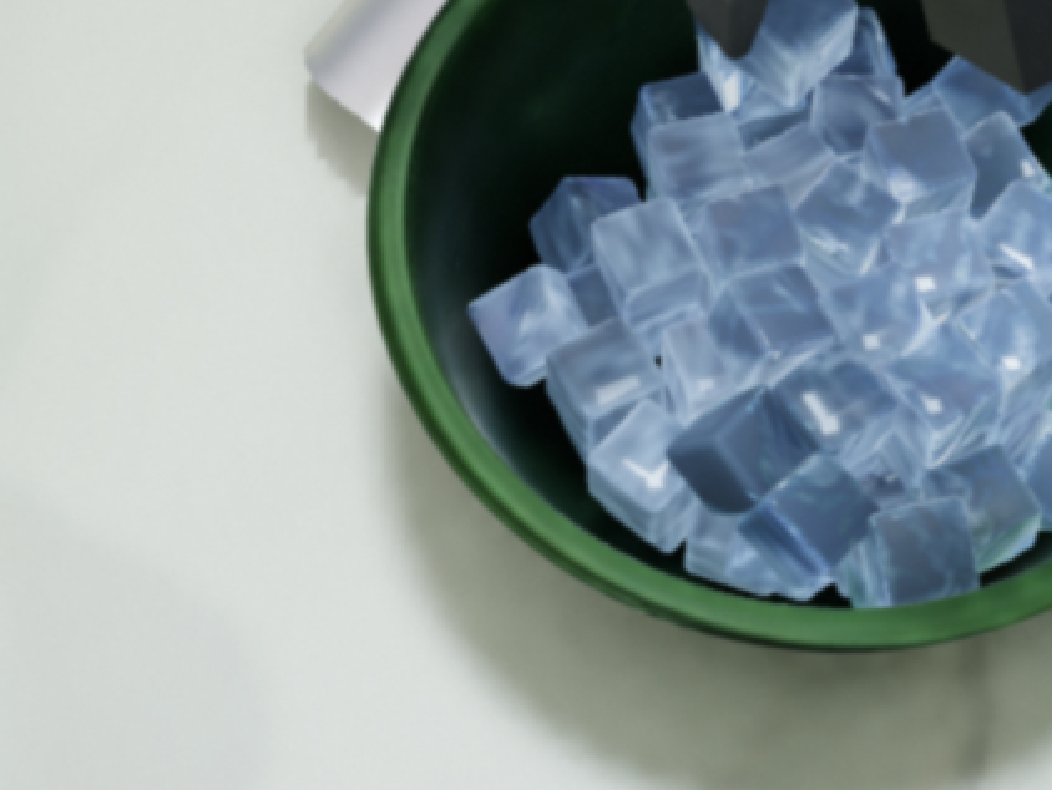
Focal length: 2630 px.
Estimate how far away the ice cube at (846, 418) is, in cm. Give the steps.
Physical size ≈ 2.2 cm
Opposite edges: (808, 360), (869, 453)
Apparent size = √((869 − 808)² + (453 − 360)²) = 111 px
Distance = focal length × physical size / apparent size = 2630 × 2.2 / 111 = 52.1 cm
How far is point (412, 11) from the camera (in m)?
0.56
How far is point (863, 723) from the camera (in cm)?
51.9
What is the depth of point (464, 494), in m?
0.54
